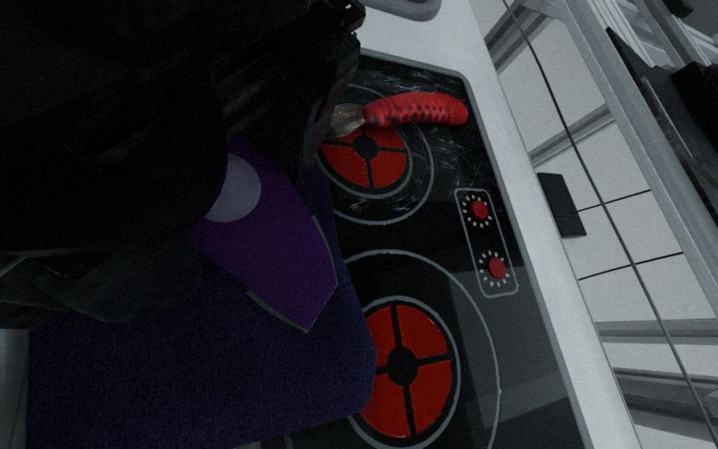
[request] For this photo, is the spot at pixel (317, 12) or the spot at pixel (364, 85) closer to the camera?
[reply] the spot at pixel (317, 12)
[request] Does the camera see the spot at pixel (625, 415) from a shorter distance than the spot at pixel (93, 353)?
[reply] no
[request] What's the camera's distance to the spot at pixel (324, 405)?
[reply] approx. 9.9 centimeters
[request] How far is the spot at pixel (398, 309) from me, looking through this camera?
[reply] approx. 13.2 centimeters
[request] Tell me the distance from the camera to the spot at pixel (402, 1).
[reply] approx. 21.9 centimeters
